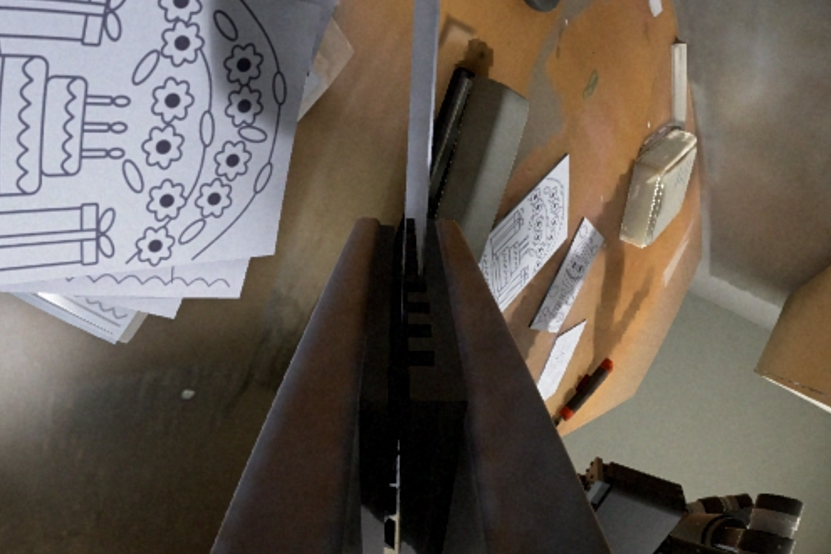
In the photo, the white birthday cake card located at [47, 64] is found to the left of the gripper.
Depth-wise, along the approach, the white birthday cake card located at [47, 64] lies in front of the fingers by 4.5 cm.
